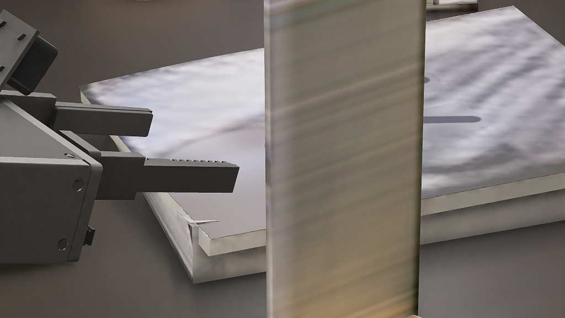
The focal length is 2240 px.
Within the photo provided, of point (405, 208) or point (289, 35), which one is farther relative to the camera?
point (405, 208)

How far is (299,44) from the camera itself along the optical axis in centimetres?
103.2

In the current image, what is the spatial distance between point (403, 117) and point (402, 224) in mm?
60

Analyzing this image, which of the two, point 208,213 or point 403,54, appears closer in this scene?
point 403,54

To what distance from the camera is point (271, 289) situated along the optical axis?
42.54 inches

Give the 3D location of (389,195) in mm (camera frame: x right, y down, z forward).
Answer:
(53, 18, 1106)

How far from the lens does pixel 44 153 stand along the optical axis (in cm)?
88.1

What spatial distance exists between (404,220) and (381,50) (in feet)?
0.33

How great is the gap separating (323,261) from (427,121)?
268mm

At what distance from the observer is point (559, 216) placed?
4.241 feet

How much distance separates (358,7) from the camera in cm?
104.6

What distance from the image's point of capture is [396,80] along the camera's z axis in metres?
1.08

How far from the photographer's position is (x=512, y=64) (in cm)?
141.6

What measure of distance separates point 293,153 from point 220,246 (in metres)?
0.17

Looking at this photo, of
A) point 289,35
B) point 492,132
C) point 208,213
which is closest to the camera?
point 289,35

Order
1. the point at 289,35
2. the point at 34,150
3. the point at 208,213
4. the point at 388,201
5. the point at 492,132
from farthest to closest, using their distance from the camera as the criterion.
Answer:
the point at 492,132 → the point at 208,213 → the point at 388,201 → the point at 289,35 → the point at 34,150

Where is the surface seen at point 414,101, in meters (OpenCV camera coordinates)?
(0.064, -0.028, 1.092)

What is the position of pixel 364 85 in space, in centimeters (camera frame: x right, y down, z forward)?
(3.9, -3.5, 106.7)

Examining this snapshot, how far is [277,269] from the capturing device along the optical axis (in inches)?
42.41

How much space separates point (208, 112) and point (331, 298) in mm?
281

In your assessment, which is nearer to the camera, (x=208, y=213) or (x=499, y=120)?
(x=208, y=213)

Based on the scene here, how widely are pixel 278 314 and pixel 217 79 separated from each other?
0.34 m

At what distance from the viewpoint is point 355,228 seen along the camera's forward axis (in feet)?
3.61
